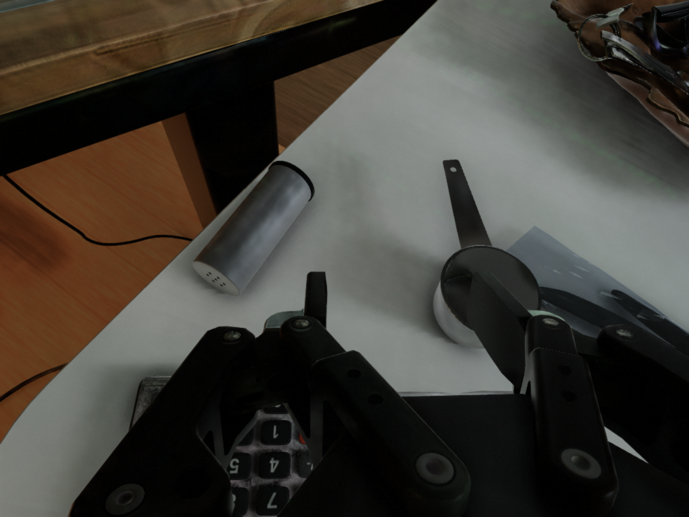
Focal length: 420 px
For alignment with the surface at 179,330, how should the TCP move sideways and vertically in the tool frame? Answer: Left 109 millimetres; down 51 millimetres
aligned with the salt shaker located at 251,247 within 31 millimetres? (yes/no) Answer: No
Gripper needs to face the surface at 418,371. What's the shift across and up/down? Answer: Right 23 millimetres; down 71 millimetres
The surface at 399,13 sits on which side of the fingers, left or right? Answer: Right
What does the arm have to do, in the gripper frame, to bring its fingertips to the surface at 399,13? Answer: Right 67 millimetres; up 152 millimetres; forward 399 millimetres
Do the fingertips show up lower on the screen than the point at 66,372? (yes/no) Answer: No
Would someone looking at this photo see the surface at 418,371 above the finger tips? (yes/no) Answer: No
